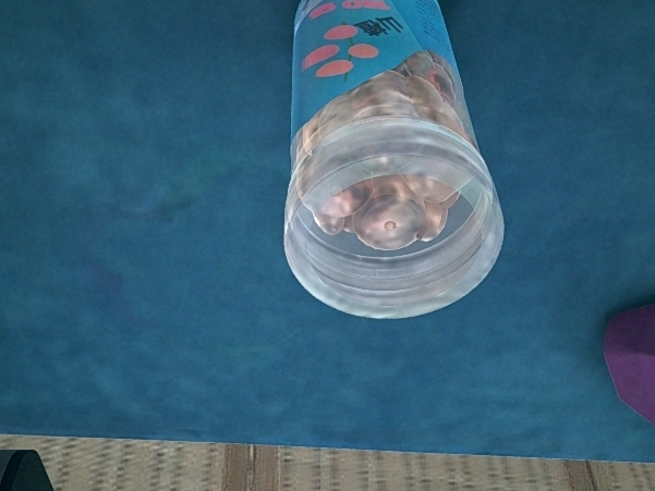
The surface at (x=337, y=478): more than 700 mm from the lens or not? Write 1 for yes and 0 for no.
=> 1
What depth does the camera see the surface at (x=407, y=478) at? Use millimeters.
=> ~1019 mm
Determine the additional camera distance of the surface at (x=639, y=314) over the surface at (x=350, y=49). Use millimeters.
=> ~143 mm
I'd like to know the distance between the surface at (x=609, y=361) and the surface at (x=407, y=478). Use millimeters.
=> ~702 mm
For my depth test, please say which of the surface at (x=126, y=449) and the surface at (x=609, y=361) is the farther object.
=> the surface at (x=126, y=449)
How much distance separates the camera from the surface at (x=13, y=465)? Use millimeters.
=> ~100 mm
